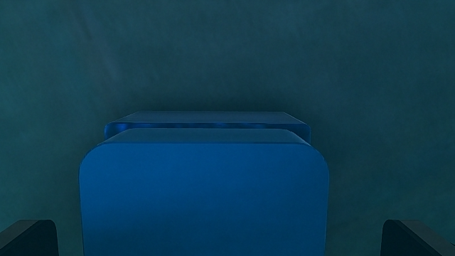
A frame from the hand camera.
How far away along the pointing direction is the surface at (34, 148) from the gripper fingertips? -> 0.047 m
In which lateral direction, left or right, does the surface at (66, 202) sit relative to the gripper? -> left
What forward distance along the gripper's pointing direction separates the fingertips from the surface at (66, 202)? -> 0.048 m
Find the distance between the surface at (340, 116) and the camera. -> 0.132 m
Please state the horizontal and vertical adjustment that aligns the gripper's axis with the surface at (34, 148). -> 0.080 m left, 0.016 m up
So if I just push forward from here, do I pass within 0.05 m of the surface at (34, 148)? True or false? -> false
